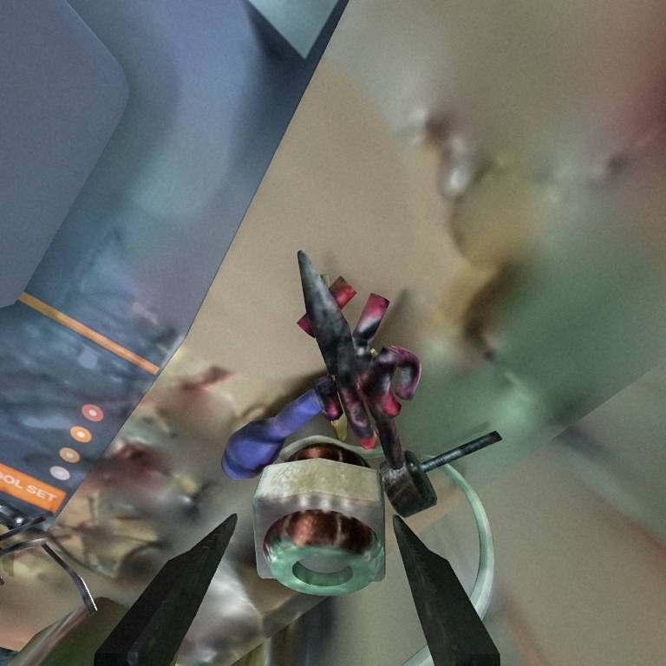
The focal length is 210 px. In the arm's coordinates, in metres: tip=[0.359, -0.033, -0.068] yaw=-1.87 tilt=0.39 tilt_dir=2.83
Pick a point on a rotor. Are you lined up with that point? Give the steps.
Rotor: at (414, 496)
Spot straight below the gripper: (317, 483)
Offset right in the picture ≈ 0.065 m
Offset up in the picture ≈ -0.011 m
Picture right, in the arm's axes = (cos(yaw), sin(yaw)) = (cos(-1.87), sin(-1.87)) = (-0.295, -0.956)
Picture up, in the arm's axes = (-sin(yaw), cos(yaw)) = (0.956, -0.295)
Move = offset right · picture right + offset up · picture up = 0.065 · (-0.295, -0.956) + (-0.011) · (0.956, -0.295) = (-0.030, -0.059) m
Goal = tip + move = (0.359, -0.033) + (-0.030, -0.059) = (0.329, -0.092) m
Distance to move = √((-0.030)² + (-0.059)²) = 0.066 m
Lined up (within 0.02 m)? 0.066 ≥ 0.02, so no
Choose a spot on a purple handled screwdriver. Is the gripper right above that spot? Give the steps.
Purple handled screwdriver: at (253, 436)
Spot straight below the gripper: (317, 483)
Offset right in the picture ≈ -0.043 m
Offset up in the picture ≈ 0.027 m
Picture right, in the arm's axes = (cos(yaw), sin(yaw)) = (cos(-1.87), sin(-1.87)) = (-0.295, -0.956)
Picture up, in the arm's axes = (-sin(yaw), cos(yaw)) = (0.956, -0.295)
Move = offset right · picture right + offset up · picture up = -0.043 · (-0.295, -0.956) + 0.027 · (0.956, -0.295) = (0.038, 0.033) m
Goal = tip + move = (0.359, -0.033) + (0.038, 0.033) = (0.397, 0.000) m
Distance to move = √(0.038² + 0.033²) = 0.050 m
Lined up (within 0.02 m)? 0.050 ≥ 0.02, so no
